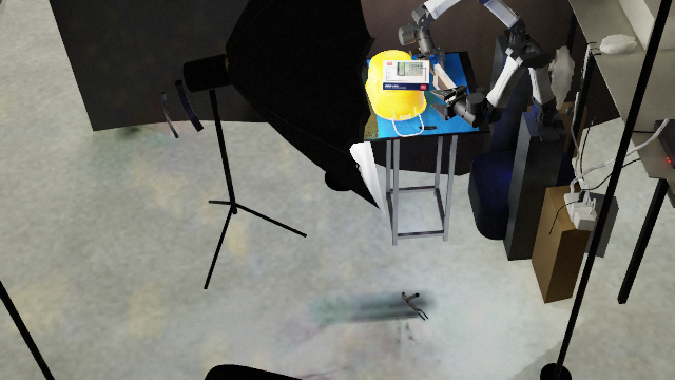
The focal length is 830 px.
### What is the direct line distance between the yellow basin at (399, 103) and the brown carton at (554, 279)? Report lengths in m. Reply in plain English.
Looks like 0.97 m.

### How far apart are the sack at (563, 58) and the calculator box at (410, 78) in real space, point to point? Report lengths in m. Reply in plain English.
Close to 0.93 m.

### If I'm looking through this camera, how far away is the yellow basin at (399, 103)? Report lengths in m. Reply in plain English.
About 3.14 m.

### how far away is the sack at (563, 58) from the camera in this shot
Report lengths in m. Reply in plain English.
Maybe 3.65 m.

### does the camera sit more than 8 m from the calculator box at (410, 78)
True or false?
false

